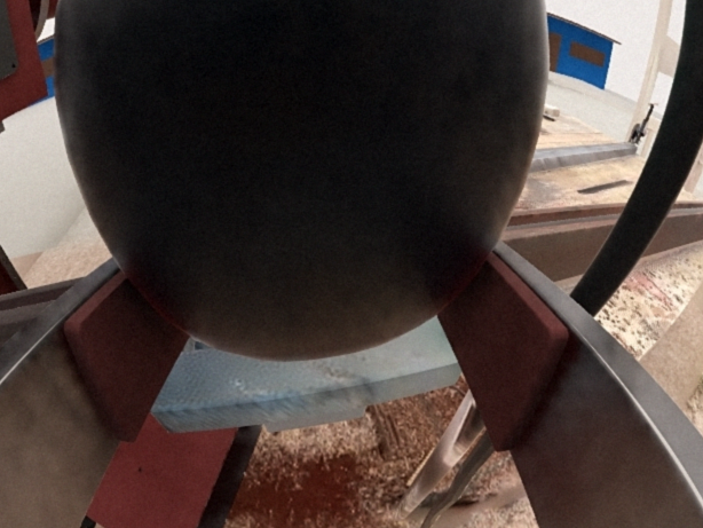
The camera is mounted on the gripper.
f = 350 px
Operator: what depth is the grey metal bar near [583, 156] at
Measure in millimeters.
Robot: 578 mm
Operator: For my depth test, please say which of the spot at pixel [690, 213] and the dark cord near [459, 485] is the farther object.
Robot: The spot at pixel [690, 213]
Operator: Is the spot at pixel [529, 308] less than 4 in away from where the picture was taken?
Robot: Yes
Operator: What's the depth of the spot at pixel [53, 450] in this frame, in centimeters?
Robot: 2.6 cm
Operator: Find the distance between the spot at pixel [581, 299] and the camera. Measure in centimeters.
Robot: 6.8 cm
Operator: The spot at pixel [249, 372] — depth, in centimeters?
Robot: 12.2 cm
